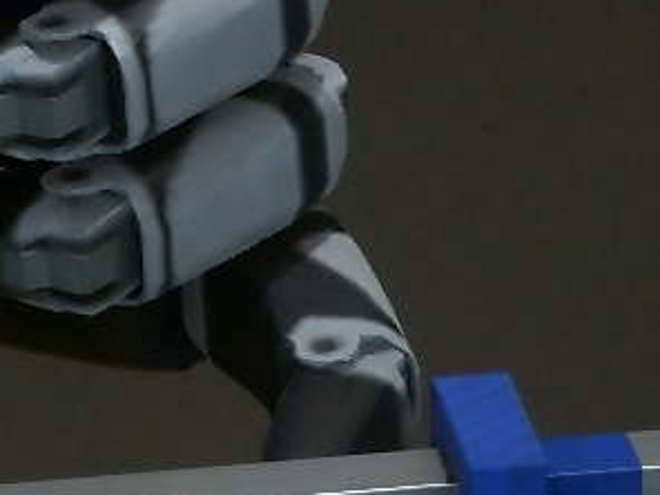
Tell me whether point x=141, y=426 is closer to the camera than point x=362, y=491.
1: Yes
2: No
2
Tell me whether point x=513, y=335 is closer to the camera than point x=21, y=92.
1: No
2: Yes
1
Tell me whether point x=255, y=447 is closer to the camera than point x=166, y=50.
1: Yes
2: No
2
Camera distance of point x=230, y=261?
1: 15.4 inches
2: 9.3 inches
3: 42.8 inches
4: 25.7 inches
4
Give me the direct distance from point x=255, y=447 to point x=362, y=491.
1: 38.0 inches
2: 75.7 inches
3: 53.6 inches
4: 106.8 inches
2
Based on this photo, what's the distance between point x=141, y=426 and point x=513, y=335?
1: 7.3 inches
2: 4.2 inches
1
